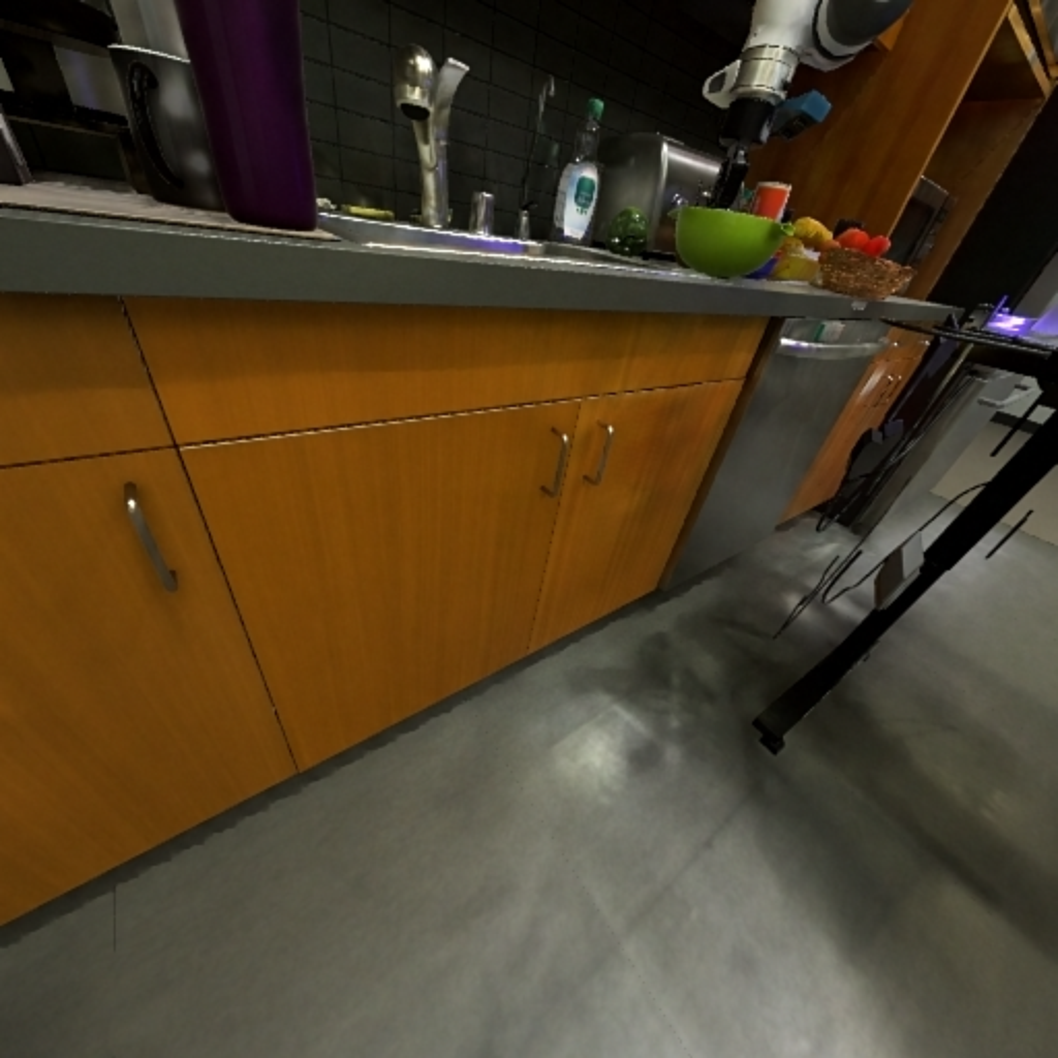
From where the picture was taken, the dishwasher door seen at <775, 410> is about 962 mm away.
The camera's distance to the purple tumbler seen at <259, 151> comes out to 313 mm.
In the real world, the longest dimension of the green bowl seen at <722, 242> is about 167 mm.
